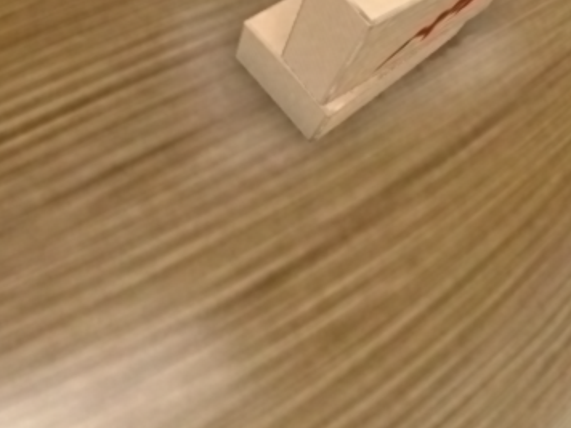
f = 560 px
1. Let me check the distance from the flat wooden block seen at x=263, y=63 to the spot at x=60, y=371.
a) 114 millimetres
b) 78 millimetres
b
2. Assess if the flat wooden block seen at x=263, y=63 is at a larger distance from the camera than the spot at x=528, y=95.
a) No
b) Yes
a
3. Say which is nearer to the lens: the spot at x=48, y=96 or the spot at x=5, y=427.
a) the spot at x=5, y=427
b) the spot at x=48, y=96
a
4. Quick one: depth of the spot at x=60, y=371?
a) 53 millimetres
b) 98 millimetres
b
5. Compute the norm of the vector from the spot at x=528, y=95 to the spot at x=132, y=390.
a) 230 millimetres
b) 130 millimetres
b
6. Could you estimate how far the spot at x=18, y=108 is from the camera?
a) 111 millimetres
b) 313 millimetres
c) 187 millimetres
a
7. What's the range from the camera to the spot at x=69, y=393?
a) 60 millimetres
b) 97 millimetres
b
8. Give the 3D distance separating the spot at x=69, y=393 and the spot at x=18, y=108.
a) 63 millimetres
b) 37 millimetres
a
